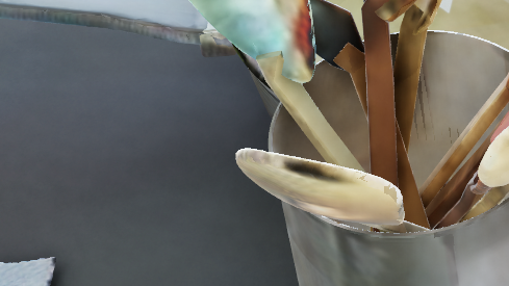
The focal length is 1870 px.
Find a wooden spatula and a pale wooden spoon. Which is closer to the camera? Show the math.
Wooden spatula: pixel (454, 157), depth ≈ 86.8 cm
Pale wooden spoon: pixel (340, 192), depth ≈ 70.2 cm
Compare the depths: 70.2 < 86.8
Closer to the camera: pale wooden spoon
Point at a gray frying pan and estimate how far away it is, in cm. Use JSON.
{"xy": [128, 9], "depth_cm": 105.0}
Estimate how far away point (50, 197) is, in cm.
105.1
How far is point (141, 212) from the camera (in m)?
1.032
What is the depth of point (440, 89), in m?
0.903
